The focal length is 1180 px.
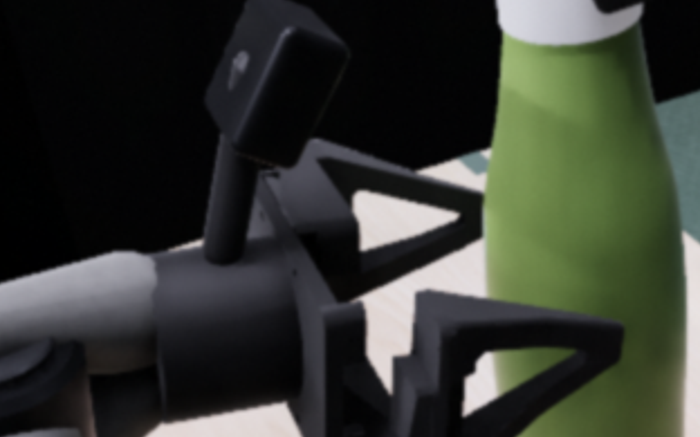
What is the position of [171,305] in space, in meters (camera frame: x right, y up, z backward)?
(-0.056, -0.027, -0.365)

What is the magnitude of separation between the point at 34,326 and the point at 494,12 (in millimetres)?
1993

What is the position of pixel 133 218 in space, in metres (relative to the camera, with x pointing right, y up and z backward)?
(-0.401, 0.000, -2.156)

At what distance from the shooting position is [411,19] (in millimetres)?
2193

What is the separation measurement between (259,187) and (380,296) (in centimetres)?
49.4

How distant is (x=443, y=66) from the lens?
2.263 meters

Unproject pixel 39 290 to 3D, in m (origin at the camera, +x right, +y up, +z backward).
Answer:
(-0.091, -0.021, -0.341)

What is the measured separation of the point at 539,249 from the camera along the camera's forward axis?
39.3 centimetres

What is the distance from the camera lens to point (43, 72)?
6.447 ft

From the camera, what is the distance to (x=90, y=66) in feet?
6.575

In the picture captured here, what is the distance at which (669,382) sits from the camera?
42.7 centimetres

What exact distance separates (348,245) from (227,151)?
57 mm

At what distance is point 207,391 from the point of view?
14.59 inches

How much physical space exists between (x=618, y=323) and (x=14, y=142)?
5.735 feet

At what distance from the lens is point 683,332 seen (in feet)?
1.395

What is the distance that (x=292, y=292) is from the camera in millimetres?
375
